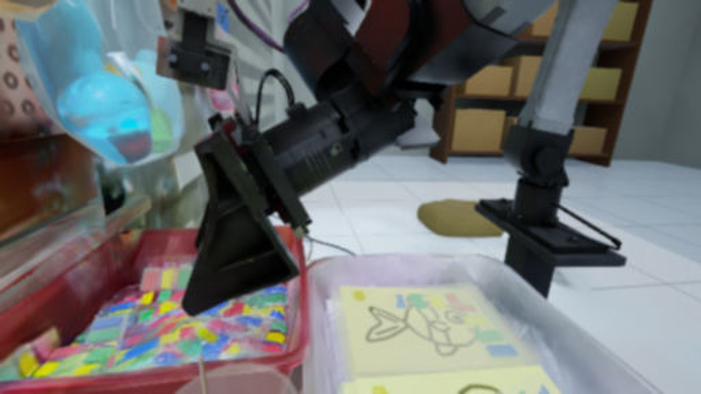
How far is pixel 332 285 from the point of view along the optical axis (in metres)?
0.302

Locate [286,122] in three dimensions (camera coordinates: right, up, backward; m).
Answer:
(-0.046, 0.054, -0.242)

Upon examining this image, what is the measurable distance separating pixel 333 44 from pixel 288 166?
0.104 m

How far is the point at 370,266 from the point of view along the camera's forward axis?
307mm

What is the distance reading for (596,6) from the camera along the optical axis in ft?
1.375

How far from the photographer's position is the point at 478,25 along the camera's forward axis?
0.172m

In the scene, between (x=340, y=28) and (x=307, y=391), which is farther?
(x=340, y=28)

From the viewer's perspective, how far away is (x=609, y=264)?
0.429 meters

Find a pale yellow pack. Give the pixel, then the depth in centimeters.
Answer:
(440, 323), 24.1 centimeters

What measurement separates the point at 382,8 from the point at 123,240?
32.3 centimetres

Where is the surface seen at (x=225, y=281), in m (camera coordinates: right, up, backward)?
(-0.082, -0.055, -0.220)

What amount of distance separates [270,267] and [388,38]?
6.31 inches

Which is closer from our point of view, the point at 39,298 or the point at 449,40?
the point at 449,40

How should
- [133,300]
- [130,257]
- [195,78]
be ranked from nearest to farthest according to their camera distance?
[195,78] < [133,300] < [130,257]

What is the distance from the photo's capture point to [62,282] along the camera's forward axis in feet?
0.856

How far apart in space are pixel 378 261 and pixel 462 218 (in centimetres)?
89.2

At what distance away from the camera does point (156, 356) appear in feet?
0.752

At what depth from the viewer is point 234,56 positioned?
0.204 m
